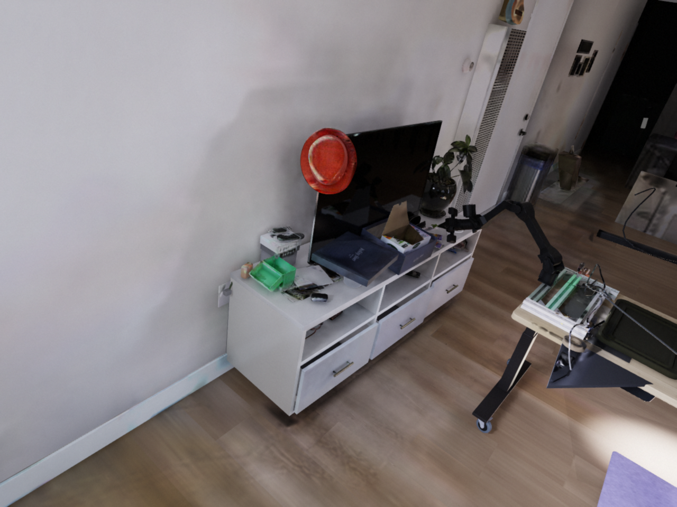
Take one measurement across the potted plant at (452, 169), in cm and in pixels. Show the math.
Real span ≈ 43.4 cm
Endpoints: (442, 211), (460, 141)
Apparent span = sqrt((460 - 442)^2 + (211 - 141)^2) = 72 px
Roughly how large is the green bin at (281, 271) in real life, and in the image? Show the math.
Real span ≈ 16.8 cm
Endpoints: (260, 262), (291, 286)
Apparent span = sqrt((291 - 260)^2 + (286 - 262)^2) = 39 px
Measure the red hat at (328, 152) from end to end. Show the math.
Real span ≈ 26.2 cm
Endpoints: (328, 127), (328, 194)
Apparent span = 194 - 127 = 67 px
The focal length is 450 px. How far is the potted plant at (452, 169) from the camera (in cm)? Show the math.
Distance = focal length * real span / apparent span = 450 * 43.4 / 72 = 271.2 cm
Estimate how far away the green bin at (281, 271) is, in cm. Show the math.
Distance = focal length * real span / apparent span = 450 * 16.8 / 39 = 193.8 cm
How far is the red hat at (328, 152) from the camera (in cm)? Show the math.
Distance = focal length * real span / apparent span = 450 * 26.2 / 67 = 176.0 cm
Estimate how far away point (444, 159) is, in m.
2.674
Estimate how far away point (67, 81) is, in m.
1.139
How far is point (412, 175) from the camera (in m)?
2.423
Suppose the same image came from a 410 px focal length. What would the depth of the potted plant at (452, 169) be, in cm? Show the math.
Distance = focal length * real span / apparent span = 410 * 43.4 / 72 = 247.1 cm
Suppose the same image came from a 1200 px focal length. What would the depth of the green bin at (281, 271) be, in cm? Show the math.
Distance = focal length * real span / apparent span = 1200 * 16.8 / 39 = 516.9 cm
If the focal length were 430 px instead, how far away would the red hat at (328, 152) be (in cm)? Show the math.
Distance = focal length * real span / apparent span = 430 * 26.2 / 67 = 168.1 cm
